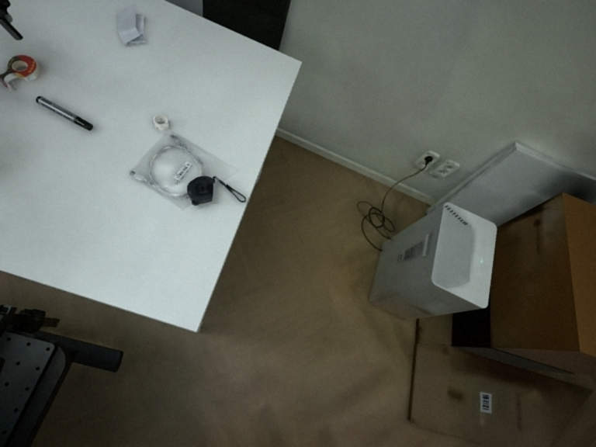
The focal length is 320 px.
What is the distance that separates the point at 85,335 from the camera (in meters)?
1.20

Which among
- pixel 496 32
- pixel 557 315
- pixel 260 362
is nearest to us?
pixel 496 32

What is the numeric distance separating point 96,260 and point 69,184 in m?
0.18

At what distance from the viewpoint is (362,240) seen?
5.373ft

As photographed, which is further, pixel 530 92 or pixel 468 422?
pixel 468 422

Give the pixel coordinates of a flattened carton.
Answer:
(459, 392)

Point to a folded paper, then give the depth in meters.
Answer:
[127,31], 0.816 meters

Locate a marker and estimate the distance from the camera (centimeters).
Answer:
(42, 100), 69.5 centimeters

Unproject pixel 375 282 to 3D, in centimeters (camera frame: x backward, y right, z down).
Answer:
(-153.4, 36.7, 27.9)

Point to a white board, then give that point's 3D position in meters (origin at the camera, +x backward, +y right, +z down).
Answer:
(438,202), at (-1.693, 0.739, -0.108)

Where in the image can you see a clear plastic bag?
(163, 158)

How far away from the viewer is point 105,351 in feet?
3.66

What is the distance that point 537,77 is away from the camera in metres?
1.07

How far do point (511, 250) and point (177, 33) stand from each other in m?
1.47

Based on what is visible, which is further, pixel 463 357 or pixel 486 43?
pixel 463 357

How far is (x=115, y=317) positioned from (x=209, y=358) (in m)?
0.39

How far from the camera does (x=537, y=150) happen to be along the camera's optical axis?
1309 millimetres

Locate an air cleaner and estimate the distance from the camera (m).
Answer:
(405, 278), 1.235 m

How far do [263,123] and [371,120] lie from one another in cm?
77.0

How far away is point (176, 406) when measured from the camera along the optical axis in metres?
1.19

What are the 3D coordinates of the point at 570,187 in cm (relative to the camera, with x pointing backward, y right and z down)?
(-134.3, 113.3, -15.0)

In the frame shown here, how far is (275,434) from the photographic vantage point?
1.24 meters

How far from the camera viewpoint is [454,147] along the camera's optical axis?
143.1 centimetres
